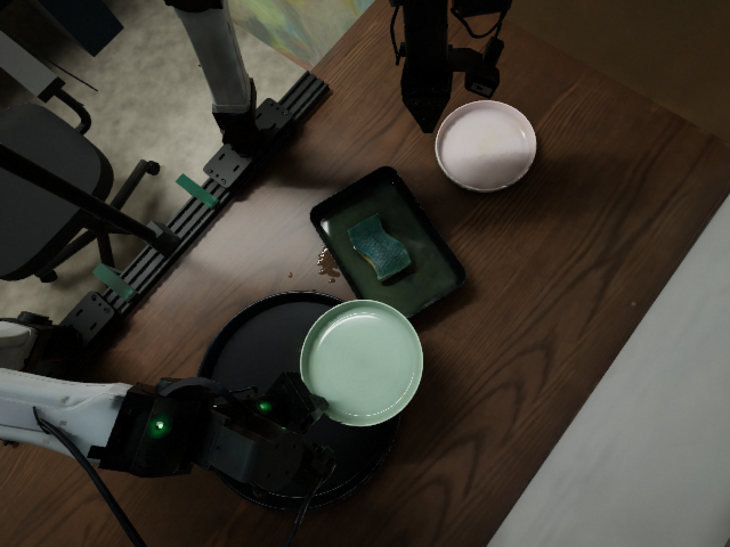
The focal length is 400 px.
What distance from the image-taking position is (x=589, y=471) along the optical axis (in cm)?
52.8

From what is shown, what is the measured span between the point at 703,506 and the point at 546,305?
389 millimetres

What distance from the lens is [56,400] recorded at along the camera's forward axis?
1.116 feet

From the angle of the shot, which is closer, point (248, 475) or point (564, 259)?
point (248, 475)

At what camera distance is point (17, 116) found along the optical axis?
1.214 metres

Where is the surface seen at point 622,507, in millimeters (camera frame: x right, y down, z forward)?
(278, 253, 431)

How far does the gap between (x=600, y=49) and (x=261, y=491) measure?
92.8 cm

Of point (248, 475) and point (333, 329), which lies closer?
point (248, 475)

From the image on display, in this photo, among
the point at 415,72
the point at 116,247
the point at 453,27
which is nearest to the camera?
the point at 415,72

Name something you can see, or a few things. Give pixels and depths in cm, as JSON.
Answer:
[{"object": "pale pink plate", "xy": [464, 148], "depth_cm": 77.7}, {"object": "pale mint-green plate", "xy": [372, 377], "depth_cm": 59.8}]

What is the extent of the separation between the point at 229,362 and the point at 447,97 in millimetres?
570

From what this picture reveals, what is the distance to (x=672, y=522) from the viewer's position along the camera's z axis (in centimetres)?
36.4

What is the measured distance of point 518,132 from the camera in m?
0.772

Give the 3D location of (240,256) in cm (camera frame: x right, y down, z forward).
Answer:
(-24.2, -3.2, 77.5)

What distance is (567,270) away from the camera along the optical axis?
71.8 cm

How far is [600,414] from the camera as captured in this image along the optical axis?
1.967 ft

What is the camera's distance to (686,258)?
27.65 inches

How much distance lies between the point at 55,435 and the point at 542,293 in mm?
695
